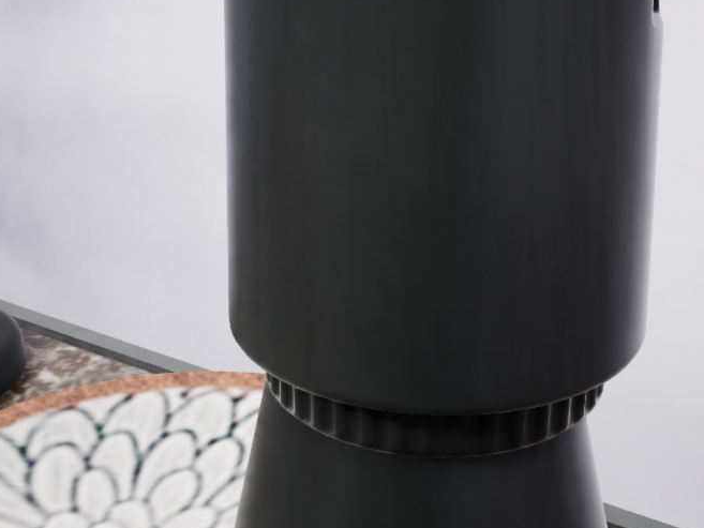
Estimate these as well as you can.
the point at (47, 431) camera depth (centimetres): 34.6
depth of the point at (286, 492) (centimetres): 5.2
distance from camera to the point at (278, 504) (centimetres): 5.3
